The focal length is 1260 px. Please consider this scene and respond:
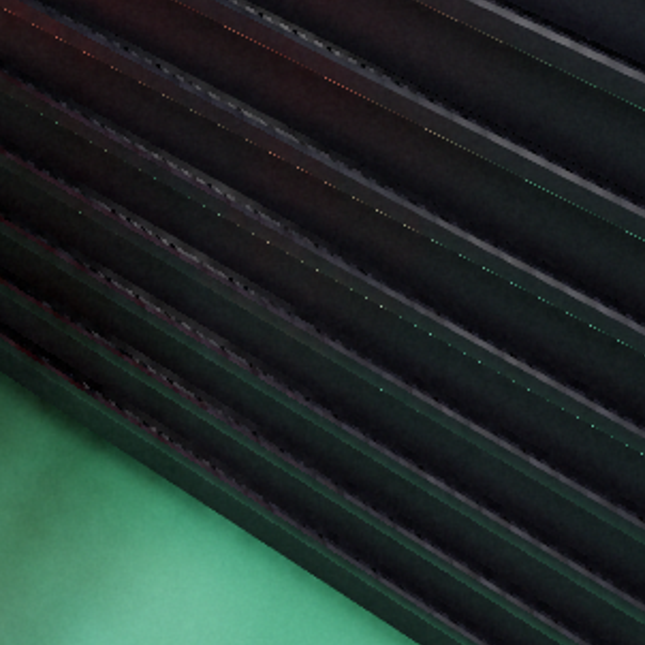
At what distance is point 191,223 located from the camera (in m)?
0.341

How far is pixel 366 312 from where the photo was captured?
32.7 cm

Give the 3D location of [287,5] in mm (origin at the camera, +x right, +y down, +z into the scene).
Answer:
(-8, -71, 278)

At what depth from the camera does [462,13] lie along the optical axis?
25.0cm

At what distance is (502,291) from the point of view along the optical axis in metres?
0.298

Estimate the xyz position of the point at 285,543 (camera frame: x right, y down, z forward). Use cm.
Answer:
(-1.3, 7.2, 41.7)

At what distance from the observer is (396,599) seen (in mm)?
392

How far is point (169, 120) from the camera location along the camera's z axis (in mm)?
320

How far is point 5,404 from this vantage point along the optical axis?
1.442 feet

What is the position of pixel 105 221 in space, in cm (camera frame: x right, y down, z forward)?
(-6.1, -2.9, 35.0)

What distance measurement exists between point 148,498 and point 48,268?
0.295 ft

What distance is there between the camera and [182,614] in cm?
40.4

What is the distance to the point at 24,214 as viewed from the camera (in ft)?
1.243
